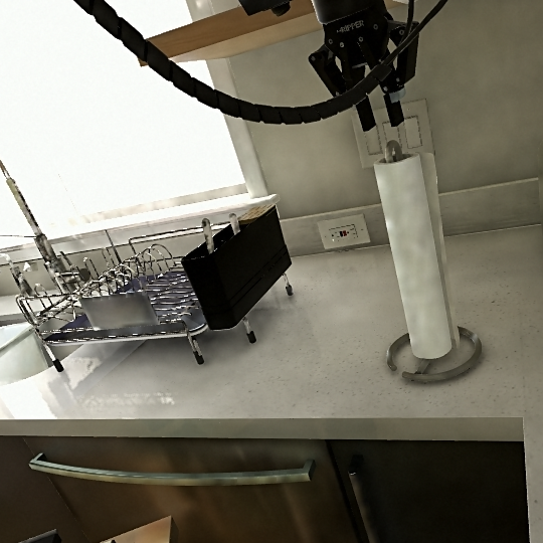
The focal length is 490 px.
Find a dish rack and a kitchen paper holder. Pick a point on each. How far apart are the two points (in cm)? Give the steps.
Dish rack: at (229, 298), depth ≈ 84.1 cm
Kitchen paper holder: at (412, 377), depth ≈ 67.6 cm
Offset across the image ≈ 31.0 cm
Depth offset = 84.1 - 67.6 = 16.5 cm
Straight-line distance = √(offset across the image² + depth offset²) = √(31.0² + 16.5²) = 35.1 cm
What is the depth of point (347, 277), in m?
1.085
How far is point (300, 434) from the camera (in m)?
0.684
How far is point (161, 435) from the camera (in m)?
0.771
